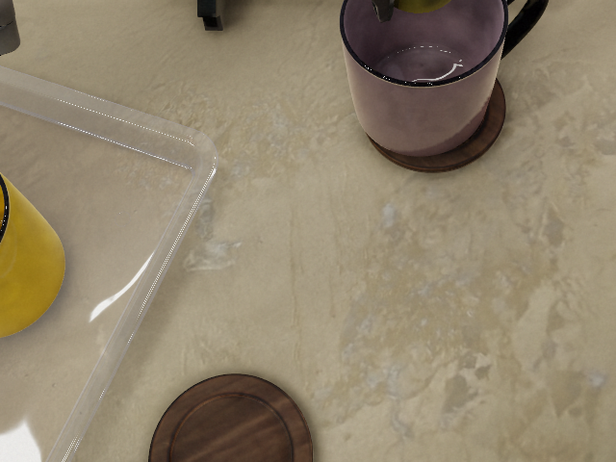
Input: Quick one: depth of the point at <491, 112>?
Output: Approximately 19.2 inches
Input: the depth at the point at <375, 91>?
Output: Approximately 16.6 inches
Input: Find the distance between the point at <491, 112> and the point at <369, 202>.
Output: Approximately 3.8 inches
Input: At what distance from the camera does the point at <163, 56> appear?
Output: Approximately 21.3 inches
